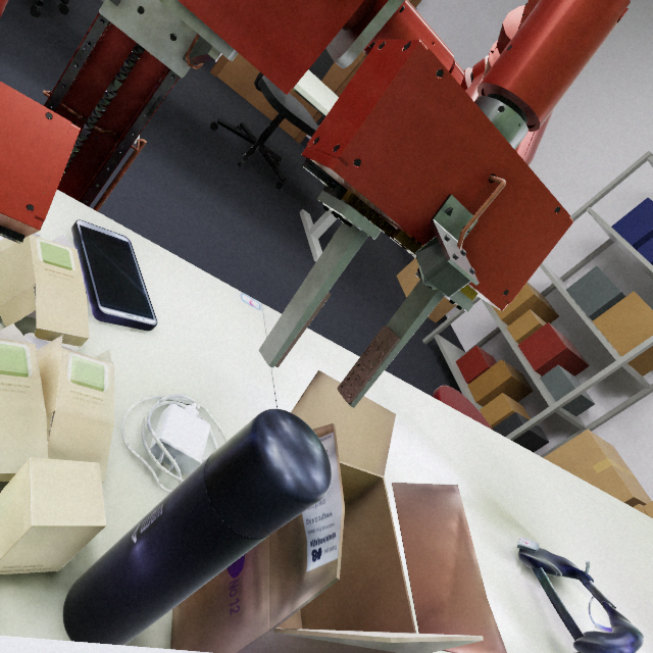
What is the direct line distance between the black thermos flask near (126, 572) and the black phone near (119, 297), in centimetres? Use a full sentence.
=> Taking depth into account, the black thermos flask near (126, 572) and the black phone near (119, 297) are 36.0 cm apart.
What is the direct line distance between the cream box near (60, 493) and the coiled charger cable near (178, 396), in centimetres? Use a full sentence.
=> Taking depth into account, the cream box near (60, 493) and the coiled charger cable near (178, 396) are 23.0 cm apart.
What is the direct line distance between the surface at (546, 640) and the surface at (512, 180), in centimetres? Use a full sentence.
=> Taking depth into account, the surface at (546, 640) and the surface at (512, 180) are 78.6 cm apart.
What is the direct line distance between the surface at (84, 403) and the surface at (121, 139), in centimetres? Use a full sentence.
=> Taking depth into account, the surface at (84, 403) and the surface at (121, 139) are 63.5 cm apart.
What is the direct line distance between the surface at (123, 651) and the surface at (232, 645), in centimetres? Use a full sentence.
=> Taking depth into account, the surface at (123, 651) and the surface at (232, 645) are 12.8 cm apart.
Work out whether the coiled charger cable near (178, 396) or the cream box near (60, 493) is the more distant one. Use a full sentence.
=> As for the coiled charger cable near (178, 396) and the cream box near (60, 493), the farther away is the coiled charger cable.
